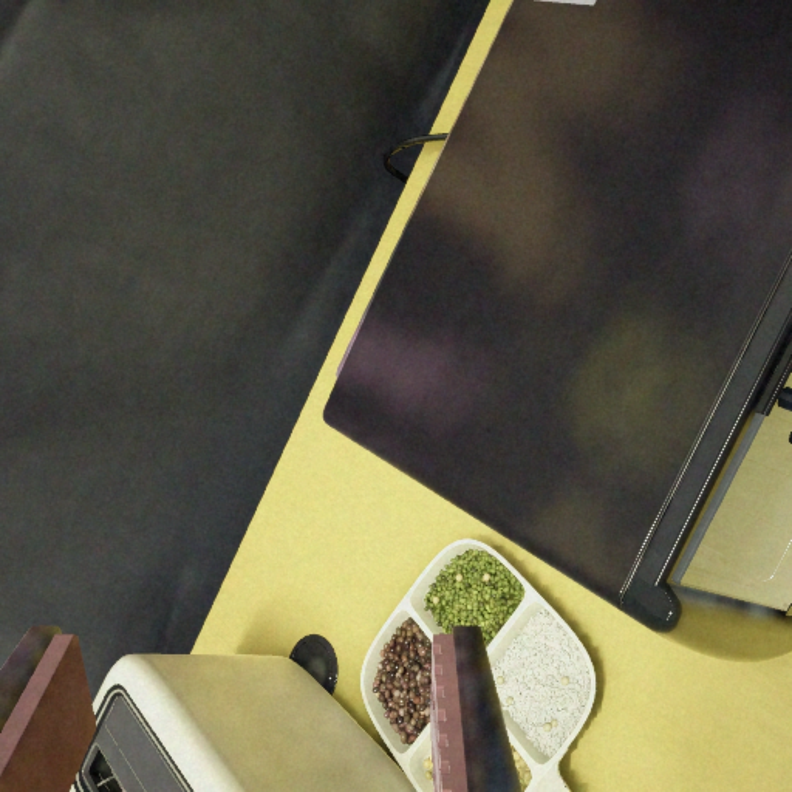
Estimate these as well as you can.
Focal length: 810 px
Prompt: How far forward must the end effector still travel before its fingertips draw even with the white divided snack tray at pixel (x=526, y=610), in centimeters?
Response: Approximately 33.8 centimeters.

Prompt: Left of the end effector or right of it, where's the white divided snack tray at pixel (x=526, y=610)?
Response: My answer: right.

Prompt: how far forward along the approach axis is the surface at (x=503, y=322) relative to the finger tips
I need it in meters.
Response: About 0.267 meters.

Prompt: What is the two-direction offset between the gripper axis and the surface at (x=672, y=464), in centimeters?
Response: The alignment correction needed for the surface at (x=672, y=464) in the gripper frame is 12.8 centimeters right and 6.6 centimeters down.

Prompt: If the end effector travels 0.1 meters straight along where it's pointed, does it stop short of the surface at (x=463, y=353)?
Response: Yes

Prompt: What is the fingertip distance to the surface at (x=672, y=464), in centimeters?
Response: The gap is 22.8 centimeters.

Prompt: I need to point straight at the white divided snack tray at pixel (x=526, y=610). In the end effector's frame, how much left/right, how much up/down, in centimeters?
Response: It's 10.9 centimeters right and 27.2 centimeters down in the gripper's frame.

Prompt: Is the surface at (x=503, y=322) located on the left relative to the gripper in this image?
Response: No

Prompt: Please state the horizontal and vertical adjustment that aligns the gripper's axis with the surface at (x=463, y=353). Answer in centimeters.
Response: In the gripper frame, pointing the fingers straight at the surface at (x=463, y=353) calls for a shift of 5.4 centimeters right and 5.7 centimeters down.

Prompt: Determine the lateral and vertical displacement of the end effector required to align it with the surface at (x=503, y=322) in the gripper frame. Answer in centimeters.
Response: To line the gripper up with the surface at (x=503, y=322) in its own frame, it should move 7.2 centimeters right and 4.0 centimeters down.

